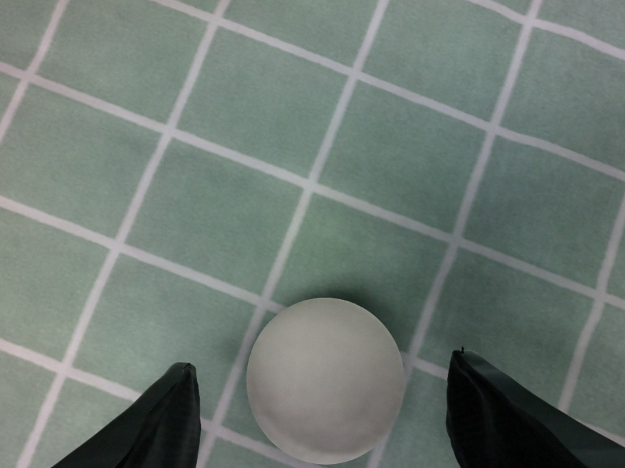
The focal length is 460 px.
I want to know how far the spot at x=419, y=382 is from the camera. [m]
Estimated at 0.138 meters.

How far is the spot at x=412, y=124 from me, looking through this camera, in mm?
About 145 millimeters from the camera.

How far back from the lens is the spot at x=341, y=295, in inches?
The camera is 5.5 inches from the spot at x=341, y=295.

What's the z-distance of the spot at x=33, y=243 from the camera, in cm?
The spot at x=33, y=243 sits about 14.0 centimeters away.

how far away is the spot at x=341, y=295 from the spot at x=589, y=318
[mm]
76 millimeters or so.

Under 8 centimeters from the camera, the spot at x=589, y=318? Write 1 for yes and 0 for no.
0

